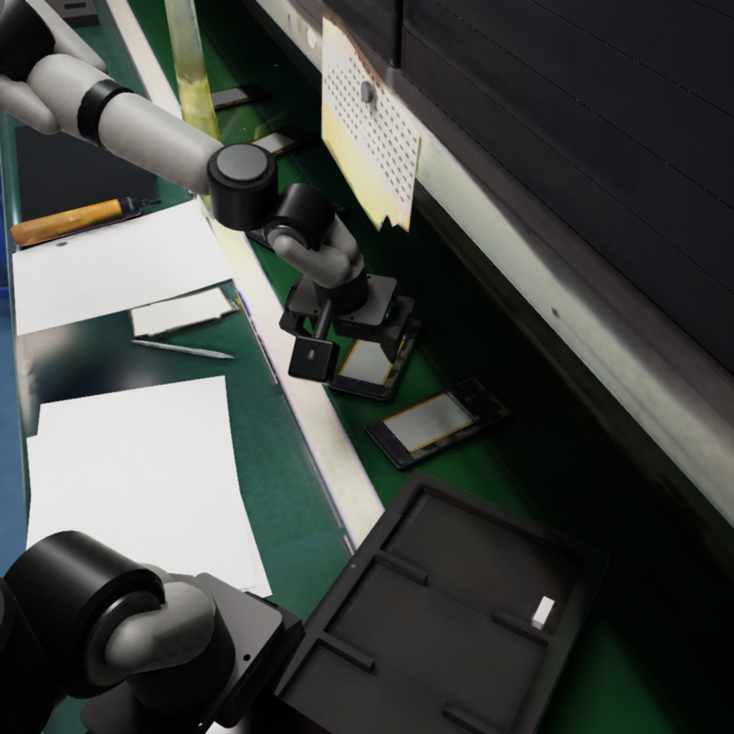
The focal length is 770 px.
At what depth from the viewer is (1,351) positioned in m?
2.080

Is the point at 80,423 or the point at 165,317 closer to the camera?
the point at 80,423

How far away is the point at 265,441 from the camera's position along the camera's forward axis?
33.51 inches

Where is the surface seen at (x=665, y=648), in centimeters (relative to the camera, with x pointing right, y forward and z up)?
(26.8, 68.8, -25.2)

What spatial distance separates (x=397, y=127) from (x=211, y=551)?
0.446 metres

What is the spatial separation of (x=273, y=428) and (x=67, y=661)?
0.563 metres

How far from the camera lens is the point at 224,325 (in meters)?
1.002

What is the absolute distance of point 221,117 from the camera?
1504 millimetres

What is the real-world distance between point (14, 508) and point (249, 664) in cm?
146.8

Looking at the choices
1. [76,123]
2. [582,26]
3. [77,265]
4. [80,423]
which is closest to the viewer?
[582,26]

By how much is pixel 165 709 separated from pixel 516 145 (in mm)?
336

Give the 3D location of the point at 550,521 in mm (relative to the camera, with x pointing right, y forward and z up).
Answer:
(189, 791, -159)

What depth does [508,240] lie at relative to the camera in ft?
1.309

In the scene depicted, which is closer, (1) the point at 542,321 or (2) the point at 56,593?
(2) the point at 56,593

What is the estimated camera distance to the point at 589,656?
682 mm

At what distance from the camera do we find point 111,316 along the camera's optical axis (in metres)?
1.016

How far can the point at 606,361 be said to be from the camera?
0.342 m
